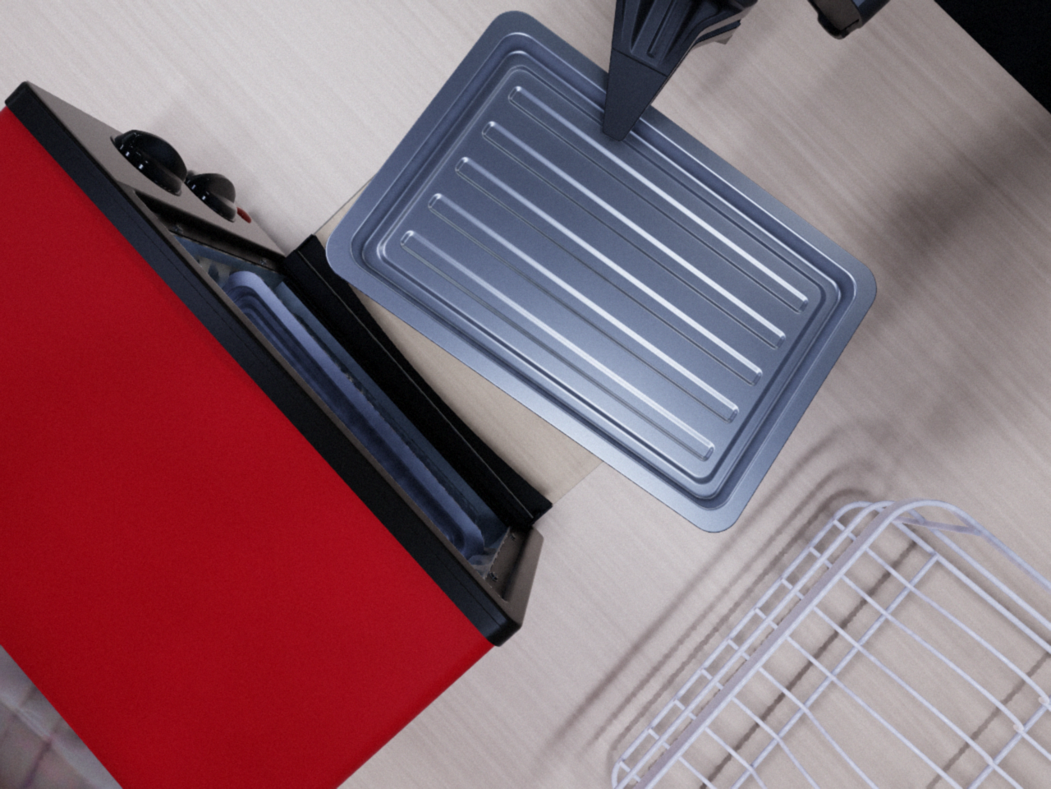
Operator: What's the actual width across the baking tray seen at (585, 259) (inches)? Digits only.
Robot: 6.0
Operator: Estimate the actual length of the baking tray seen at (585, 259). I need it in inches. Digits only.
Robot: 8.8
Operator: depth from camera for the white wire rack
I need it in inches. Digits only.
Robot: 13.7
